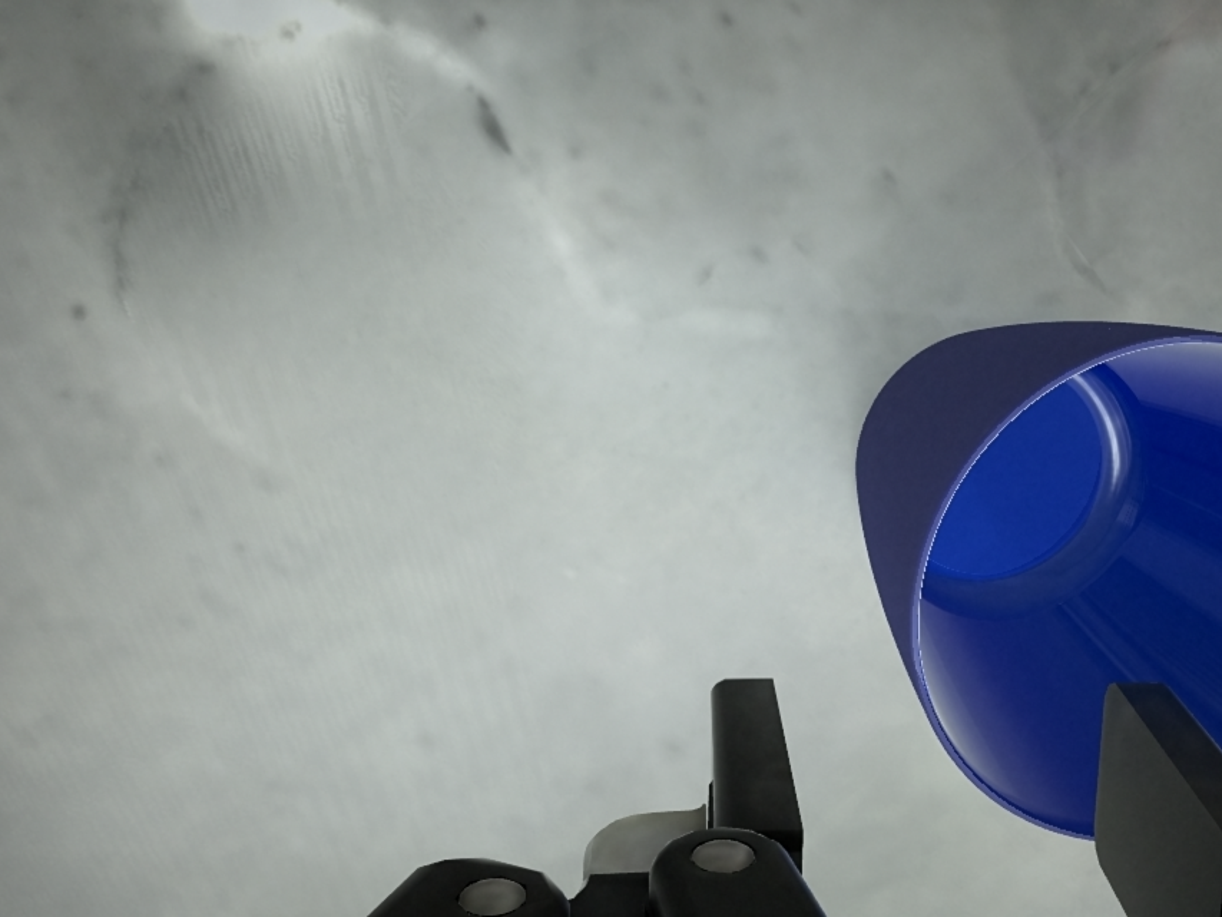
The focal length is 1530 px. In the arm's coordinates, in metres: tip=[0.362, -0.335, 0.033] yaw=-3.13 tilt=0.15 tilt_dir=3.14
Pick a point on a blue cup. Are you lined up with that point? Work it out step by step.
Blue cup: pixel (1146, 513)
Going straight down, the gripper lands at: (729, 468)
Gap right in the image: about 0.076 m
Gap up in the image: about -0.006 m
Image right, in the arm's axes = (cos(yaw), sin(yaw)) = (cos(-3.13), sin(-3.13)) = (-1.000, -0.012)
Image up, in the arm's axes = (-sin(yaw), cos(yaw)) = (0.012, -1.000)
Move = gap right * image right + gap up * image up = 0.076 * (-1.000, -0.012) + (-0.006) * (0.012, -1.000) = (-0.076, 0.005) m
Goal = tip + move = (0.362, -0.335) + (-0.076, 0.005) = (0.286, -0.330) m
Length of the move = sqrt((-0.076)^2 + 0.005^2) = 0.076 m
Lined up (within 0.02 m)? 0.076 >= 0.02, so no
